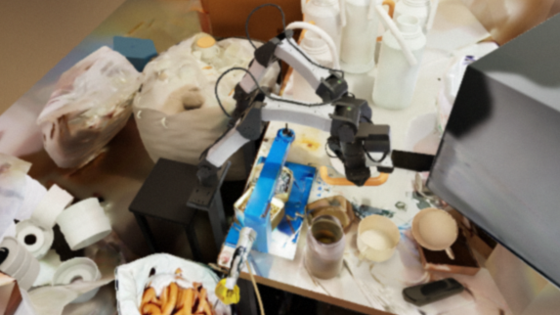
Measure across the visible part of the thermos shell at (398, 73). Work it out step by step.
Actual span ≈ 36.1 cm
Endpoints: (398, 110), (400, 15)
Span in pixels = √((400 − 398)² + (110 − 15)²) = 95 px
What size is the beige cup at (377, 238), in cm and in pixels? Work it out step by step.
Actual span ≈ 12.7 cm
Endpoints: (376, 261), (380, 215)
Span in pixels = √((380 − 376)² + (261 − 215)²) = 46 px
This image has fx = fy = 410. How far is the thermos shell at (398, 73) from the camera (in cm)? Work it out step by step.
Depth = focal length × actual span / span in pixels = 410 × 36.1 / 95 = 155.8 cm
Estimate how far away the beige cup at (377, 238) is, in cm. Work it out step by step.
Depth = focal length × actual span / span in pixels = 410 × 12.7 / 46 = 113.2 cm
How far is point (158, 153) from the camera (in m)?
2.050
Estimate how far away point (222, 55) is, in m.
2.243
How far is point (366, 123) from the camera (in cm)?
104.7
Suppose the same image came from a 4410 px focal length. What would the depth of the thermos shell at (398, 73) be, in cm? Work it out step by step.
Depth = focal length × actual span / span in pixels = 4410 × 36.1 / 95 = 1675.8 cm
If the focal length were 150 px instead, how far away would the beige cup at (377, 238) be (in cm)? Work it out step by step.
Depth = focal length × actual span / span in pixels = 150 × 12.7 / 46 = 41.4 cm
